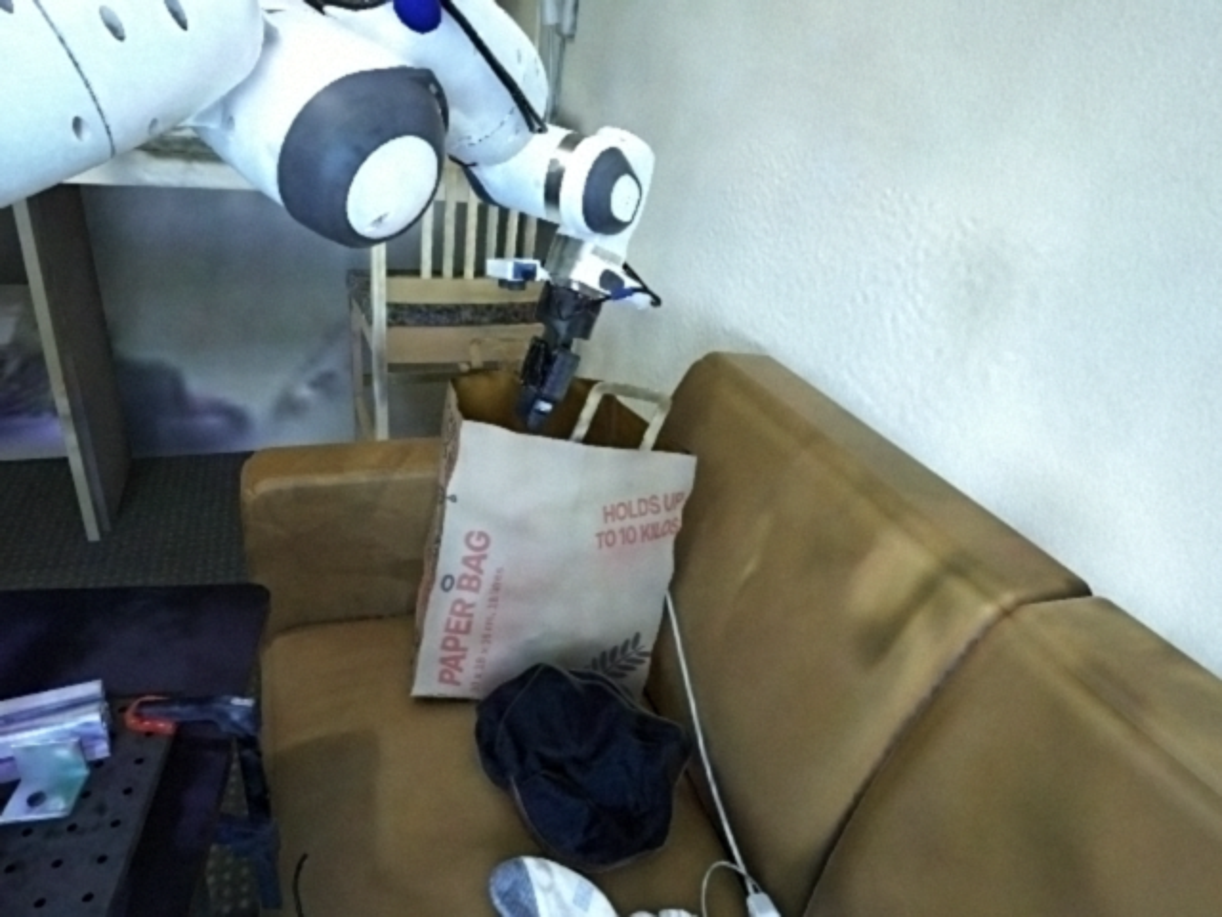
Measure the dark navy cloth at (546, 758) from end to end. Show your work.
Actual size ≈ 24.1 cm
Edges: (475, 738), (673, 795)
Apparent size = √((673 − 475)² + (795 − 738)²) = 206 px
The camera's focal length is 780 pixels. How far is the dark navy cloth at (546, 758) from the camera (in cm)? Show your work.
Distance = focal length × actual size / apparent size = 780 × 24.1 / 206 = 91.3 cm
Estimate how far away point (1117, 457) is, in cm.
69.1
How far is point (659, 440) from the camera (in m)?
0.973
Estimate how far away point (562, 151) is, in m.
0.792
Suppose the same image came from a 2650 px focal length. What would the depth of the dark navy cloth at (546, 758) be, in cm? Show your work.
Distance = focal length × actual size / apparent size = 2650 × 24.1 / 206 = 310.0 cm
